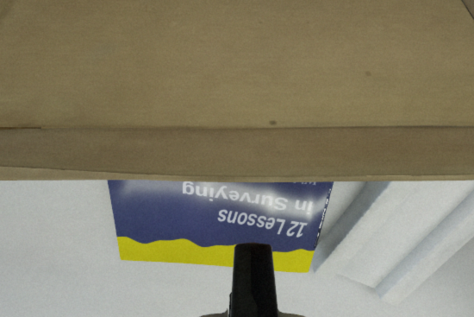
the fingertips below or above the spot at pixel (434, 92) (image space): Below
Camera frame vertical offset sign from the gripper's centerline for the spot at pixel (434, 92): Up
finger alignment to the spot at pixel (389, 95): Right by 5.8cm / up by 5.1cm
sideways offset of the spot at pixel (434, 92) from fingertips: Right by 7.7cm
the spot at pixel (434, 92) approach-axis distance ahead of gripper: 4.4cm
